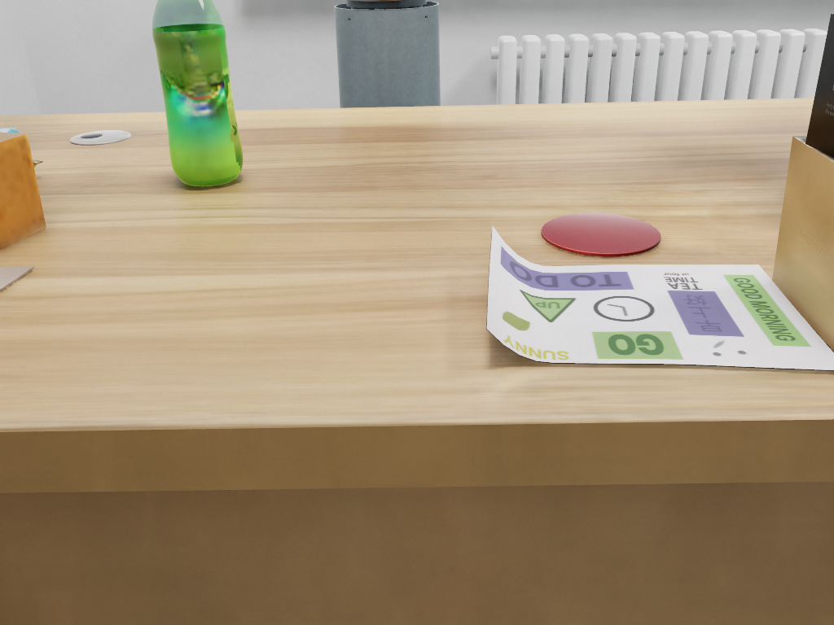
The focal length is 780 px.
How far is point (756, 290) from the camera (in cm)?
49.4
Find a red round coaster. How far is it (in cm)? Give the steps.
Position in the image: (570, 238)
Edges: (541, 234), (661, 234)
Apparent span = 661 - 541 = 120 px
True span: about 8.8 cm
Depth = focal length * true span / apparent span = 780 * 8.8 / 120 = 57.2 cm
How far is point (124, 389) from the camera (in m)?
0.408
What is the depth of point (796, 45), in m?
1.950
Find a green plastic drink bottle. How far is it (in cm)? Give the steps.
Position in the image: (199, 56)
Edges: (162, 96), (231, 86)
Apparent span = sqrt((231 - 162)^2 + (96 - 86)^2) = 70 px
True span: about 6.1 cm
Depth = focal length * true span / apparent span = 780 * 6.1 / 70 = 68.0 cm
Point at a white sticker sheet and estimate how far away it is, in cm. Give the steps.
Position in the image: (704, 334)
Edges: (487, 290), (820, 338)
Apparent span = sqrt((820 - 487)^2 + (338 - 290)^2) = 336 px
True span: about 18.8 cm
Depth = focal length * true span / apparent span = 780 * 18.8 / 336 = 43.6 cm
